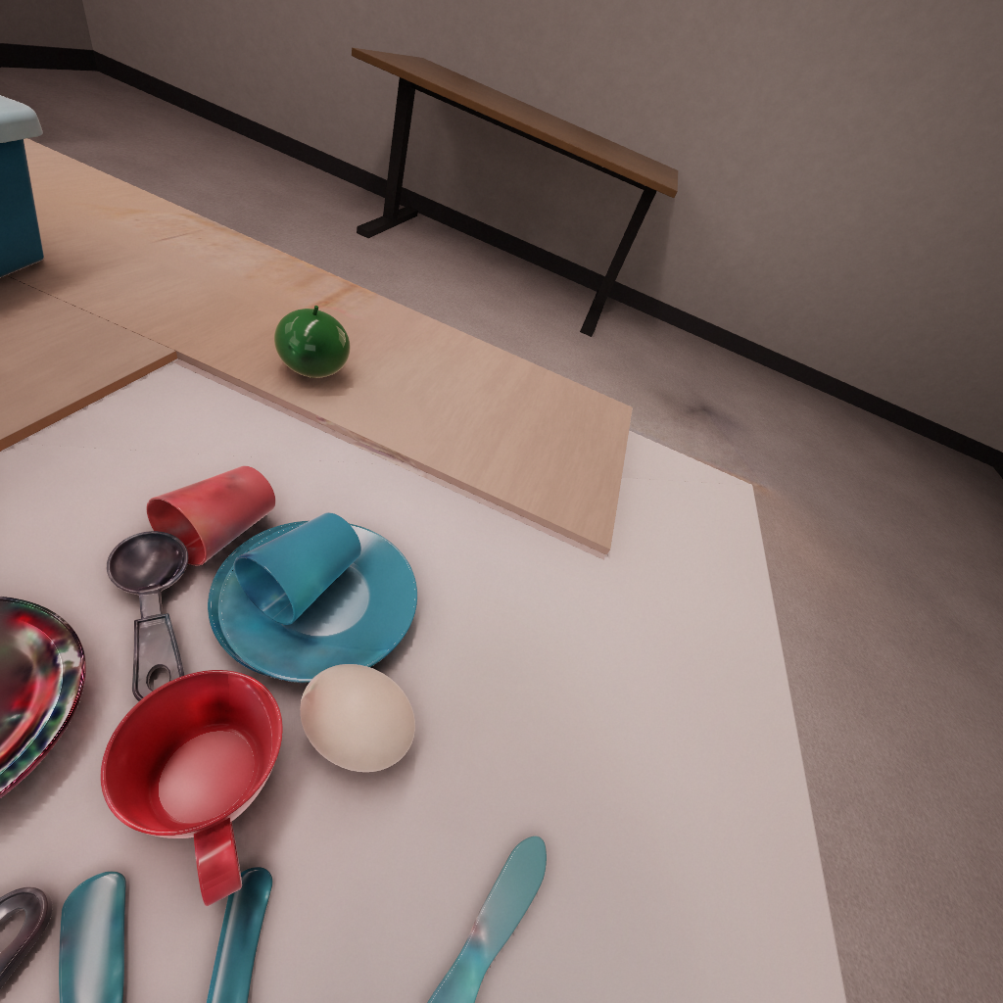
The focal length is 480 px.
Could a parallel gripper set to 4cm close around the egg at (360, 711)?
No
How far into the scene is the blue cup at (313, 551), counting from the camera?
24.7cm
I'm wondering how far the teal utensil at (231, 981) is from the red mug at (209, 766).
7.4cm
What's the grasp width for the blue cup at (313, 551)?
3.6cm
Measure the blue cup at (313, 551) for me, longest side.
6.4cm
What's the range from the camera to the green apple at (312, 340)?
36.7cm
